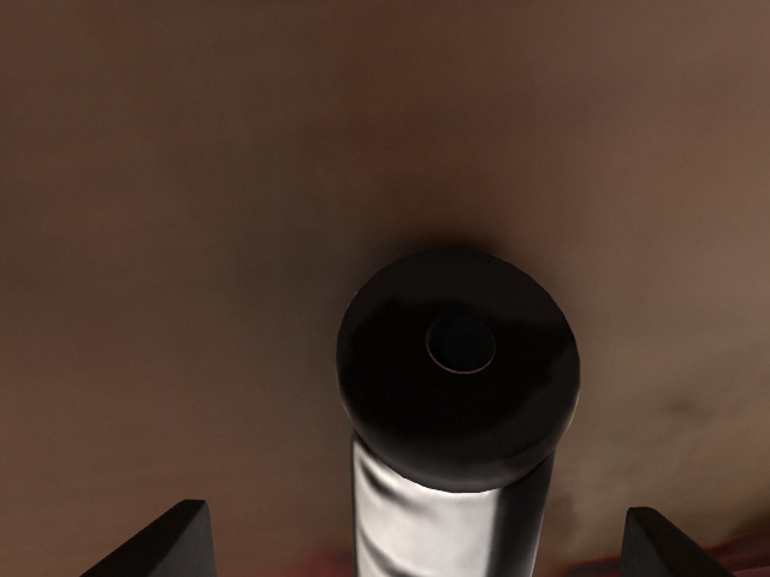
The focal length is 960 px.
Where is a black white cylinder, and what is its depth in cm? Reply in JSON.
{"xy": [487, 344], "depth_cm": 10.4}
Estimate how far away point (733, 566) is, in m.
0.17
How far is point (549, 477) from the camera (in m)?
0.11
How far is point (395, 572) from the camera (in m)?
0.12
